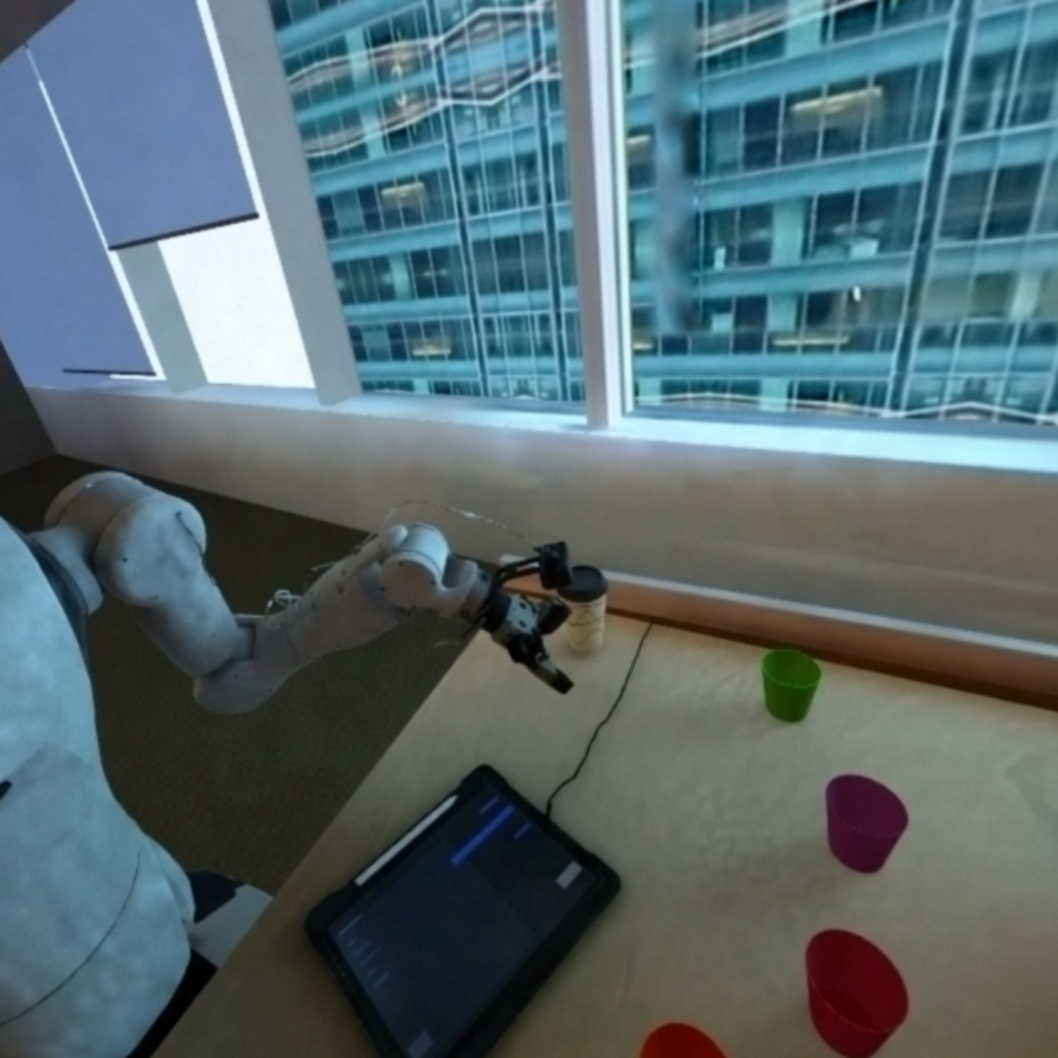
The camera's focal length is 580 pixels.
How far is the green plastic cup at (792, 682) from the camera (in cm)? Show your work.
Real span ≈ 10.8 cm
Edge pixels: (792, 649), (792, 722)
Span in pixels = 722 - 649 = 73 px
Depth = focal length * real span / span in pixels = 580 * 10.8 / 73 = 85.8 cm
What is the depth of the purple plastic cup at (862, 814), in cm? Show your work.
Real span ≈ 10.2 cm
Edge pixels: (836, 857), (881, 784)
Span in pixels = sqrt((881 - 836)^2 + (857 - 784)^2) = 86 px
Depth = focal length * real span / span in pixels = 580 * 10.2 / 86 = 68.8 cm
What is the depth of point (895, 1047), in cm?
54.3
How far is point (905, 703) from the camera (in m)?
0.87
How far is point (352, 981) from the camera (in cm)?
64.3
